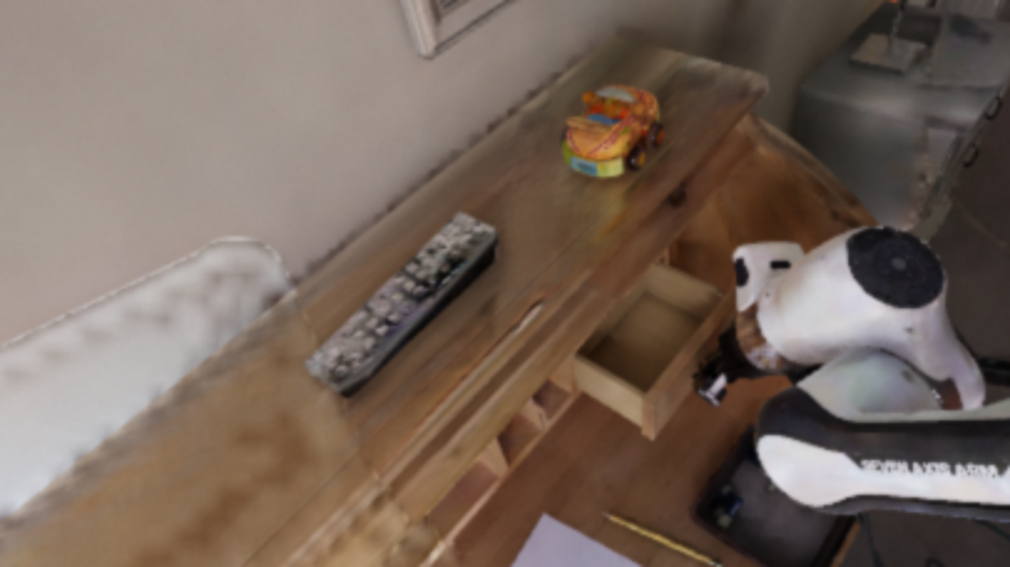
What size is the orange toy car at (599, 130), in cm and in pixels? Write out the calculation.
Actual span ≈ 10.9 cm
Edges: (564, 130), (663, 130)
Span in pixels = 663 - 564 = 99 px
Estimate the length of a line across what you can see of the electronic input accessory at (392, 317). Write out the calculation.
Actual span ≈ 21.4 cm
Edges: (325, 382), (488, 226)
Span in pixels = √((488 - 325)² + (382 - 226)²) = 226 px
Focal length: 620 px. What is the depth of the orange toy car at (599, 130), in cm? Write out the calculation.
Distance = focal length × actual span / span in pixels = 620 × 10.9 / 99 = 68.3 cm
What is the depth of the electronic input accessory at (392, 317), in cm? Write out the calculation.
Distance = focal length × actual span / span in pixels = 620 × 21.4 / 226 = 58.7 cm
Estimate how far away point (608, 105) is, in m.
0.672
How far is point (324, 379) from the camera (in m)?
0.543
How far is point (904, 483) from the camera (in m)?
0.384
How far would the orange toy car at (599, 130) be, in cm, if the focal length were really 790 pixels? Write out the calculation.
Distance = focal length × actual span / span in pixels = 790 × 10.9 / 99 = 87.0 cm
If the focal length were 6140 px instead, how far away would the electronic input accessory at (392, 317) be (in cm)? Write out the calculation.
Distance = focal length × actual span / span in pixels = 6140 × 21.4 / 226 = 581.4 cm
